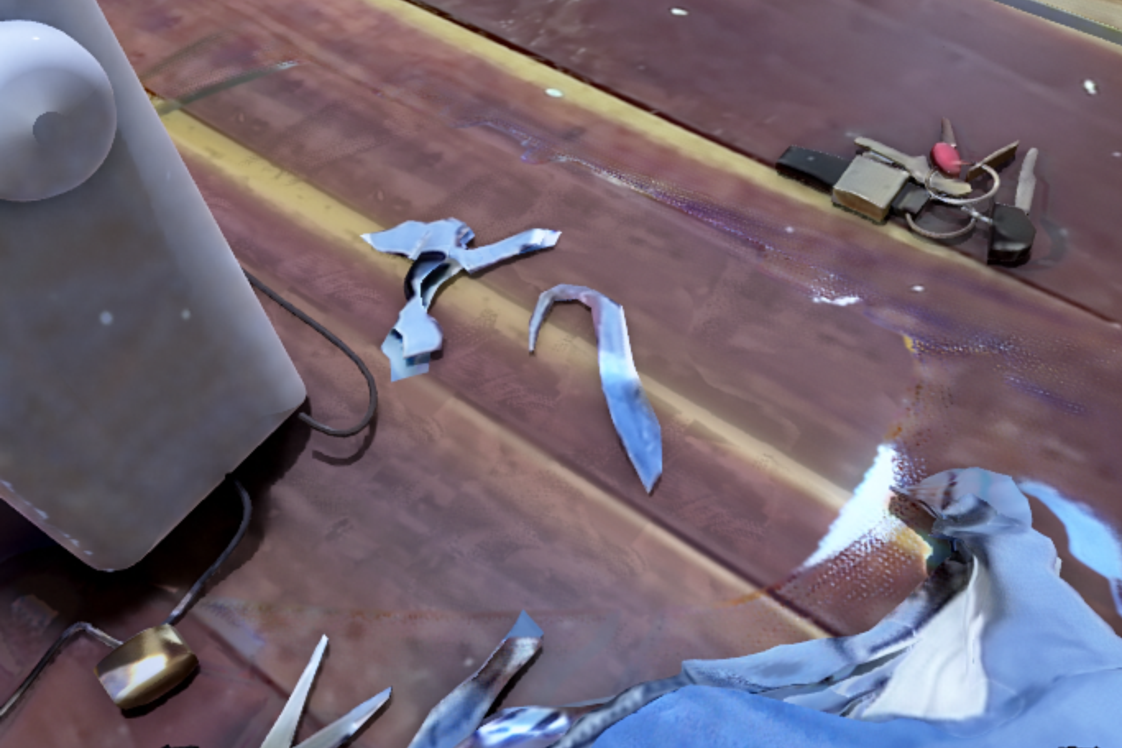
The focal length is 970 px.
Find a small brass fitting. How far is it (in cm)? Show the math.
Pixel: (143, 656)
Endpoints: (128, 639), (164, 693)
Size in pixels = √((164 − 128)² + (693 − 639)²) = 65 px
Real size ≈ 2.5 cm
Depth = focal length × real size ÷ size in pixels = 970 × 2.5 ÷ 65 = 37.3 cm
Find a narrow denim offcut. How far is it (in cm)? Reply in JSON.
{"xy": [485, 687], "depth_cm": 37.5}
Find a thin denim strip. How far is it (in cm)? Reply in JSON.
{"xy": [641, 439], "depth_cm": 44.0}
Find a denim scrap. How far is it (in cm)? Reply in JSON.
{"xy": [436, 244], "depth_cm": 50.8}
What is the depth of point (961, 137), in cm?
55.9
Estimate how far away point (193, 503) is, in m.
0.402
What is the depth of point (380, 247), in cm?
51.6
